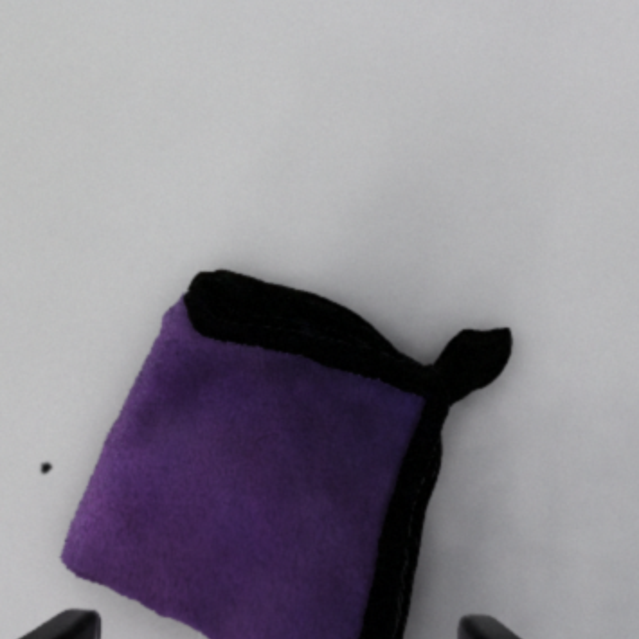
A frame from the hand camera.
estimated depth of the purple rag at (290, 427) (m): 0.160
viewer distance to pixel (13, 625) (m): 0.163
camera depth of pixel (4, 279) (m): 0.191
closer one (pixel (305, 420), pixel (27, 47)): pixel (305, 420)
